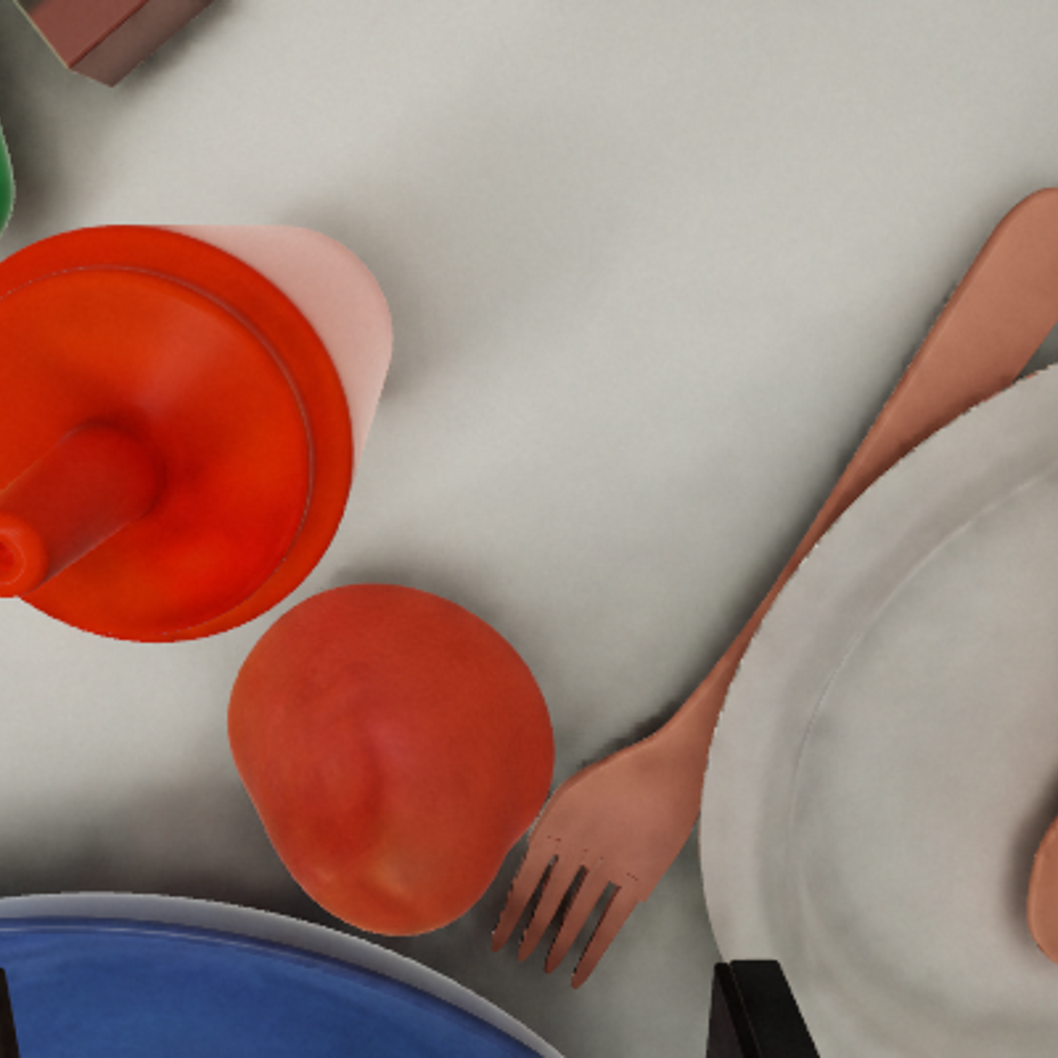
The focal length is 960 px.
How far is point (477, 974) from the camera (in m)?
0.206
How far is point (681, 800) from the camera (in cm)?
18.5
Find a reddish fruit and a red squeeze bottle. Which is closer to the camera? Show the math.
Reddish fruit: at (392, 797), depth ≈ 13.4 cm
Red squeeze bottle: at (152, 353), depth ≈ 7.2 cm
Compare the depths: 7.2 < 13.4
Closer to the camera: red squeeze bottle
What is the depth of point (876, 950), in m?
0.202
